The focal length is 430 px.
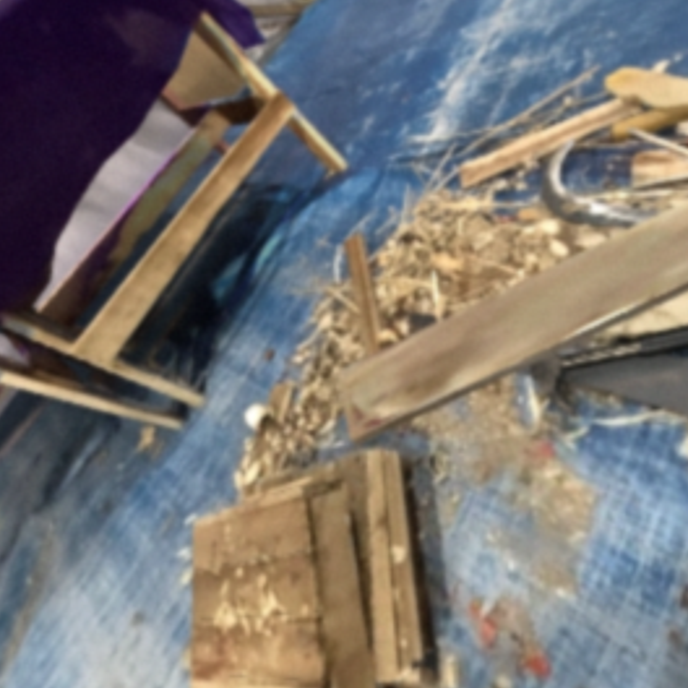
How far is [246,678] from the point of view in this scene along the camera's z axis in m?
0.56

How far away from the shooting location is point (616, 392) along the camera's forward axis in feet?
1.60

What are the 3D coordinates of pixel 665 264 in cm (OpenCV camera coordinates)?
(19.5, -5.0, 22.3)

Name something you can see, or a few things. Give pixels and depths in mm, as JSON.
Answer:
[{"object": "brown wooden block", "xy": [290, 639], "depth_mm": 515}]

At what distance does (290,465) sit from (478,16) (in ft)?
4.04

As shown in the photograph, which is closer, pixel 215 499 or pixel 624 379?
pixel 624 379

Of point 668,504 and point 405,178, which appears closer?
point 668,504

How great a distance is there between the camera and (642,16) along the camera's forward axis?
27.13 inches

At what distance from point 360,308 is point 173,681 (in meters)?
0.59

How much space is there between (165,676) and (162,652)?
0.03 metres

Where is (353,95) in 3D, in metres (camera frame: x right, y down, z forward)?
(0.046, -0.789, 1.238)

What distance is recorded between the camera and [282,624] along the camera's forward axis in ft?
1.73

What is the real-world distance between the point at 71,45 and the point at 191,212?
295mm

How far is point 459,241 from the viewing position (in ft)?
2.36

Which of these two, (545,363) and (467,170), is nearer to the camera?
(545,363)

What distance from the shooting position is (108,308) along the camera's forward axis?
2.669 feet

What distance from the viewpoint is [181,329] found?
118.6cm

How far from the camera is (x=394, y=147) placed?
0.99 metres
